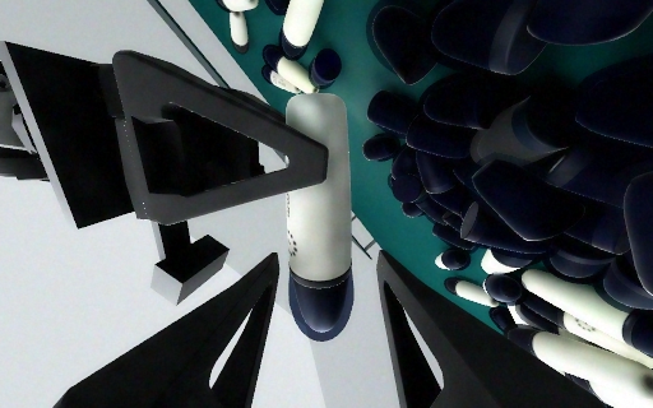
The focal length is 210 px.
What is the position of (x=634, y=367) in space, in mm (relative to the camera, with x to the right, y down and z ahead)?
(261, 139, 174)

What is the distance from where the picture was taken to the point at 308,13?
217 mm

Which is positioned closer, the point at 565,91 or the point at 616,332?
the point at 565,91

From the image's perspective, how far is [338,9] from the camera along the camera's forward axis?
0.706 ft

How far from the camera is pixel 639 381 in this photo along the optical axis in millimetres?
169

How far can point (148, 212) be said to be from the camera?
0.292 feet

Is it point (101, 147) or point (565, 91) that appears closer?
point (101, 147)

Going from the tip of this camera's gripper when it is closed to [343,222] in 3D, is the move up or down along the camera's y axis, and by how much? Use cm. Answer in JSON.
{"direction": "up", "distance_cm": 2.1}

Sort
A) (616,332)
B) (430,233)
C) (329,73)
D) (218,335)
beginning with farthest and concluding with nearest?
1. (430,233)
2. (329,73)
3. (616,332)
4. (218,335)

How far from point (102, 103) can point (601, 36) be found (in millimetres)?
201

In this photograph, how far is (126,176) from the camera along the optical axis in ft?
0.284

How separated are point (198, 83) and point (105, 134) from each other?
5.4cm

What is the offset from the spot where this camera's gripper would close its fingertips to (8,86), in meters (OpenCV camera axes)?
(-0.177, -0.096, 0.002)

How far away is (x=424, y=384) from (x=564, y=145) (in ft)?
0.470

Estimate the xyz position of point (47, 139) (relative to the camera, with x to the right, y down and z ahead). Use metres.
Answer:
(-0.101, -0.023, 0.074)

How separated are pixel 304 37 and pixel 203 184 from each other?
0.256 meters

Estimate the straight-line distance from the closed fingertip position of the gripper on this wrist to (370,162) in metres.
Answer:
0.360

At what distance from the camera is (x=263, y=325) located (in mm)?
90

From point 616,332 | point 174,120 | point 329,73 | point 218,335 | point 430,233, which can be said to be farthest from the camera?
point 430,233

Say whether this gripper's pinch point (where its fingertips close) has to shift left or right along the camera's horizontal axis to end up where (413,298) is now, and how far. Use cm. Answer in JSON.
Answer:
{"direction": "right", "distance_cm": 2.7}

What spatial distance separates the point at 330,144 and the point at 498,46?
0.099 meters

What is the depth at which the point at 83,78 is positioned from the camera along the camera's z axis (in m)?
0.080

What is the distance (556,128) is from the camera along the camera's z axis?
11.5 centimetres

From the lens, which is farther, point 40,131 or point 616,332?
point 616,332

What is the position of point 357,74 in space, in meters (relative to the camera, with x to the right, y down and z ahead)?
(0.040, -0.167, 0.265)

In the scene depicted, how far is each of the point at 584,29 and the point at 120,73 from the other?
171mm

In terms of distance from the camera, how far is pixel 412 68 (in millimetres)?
151
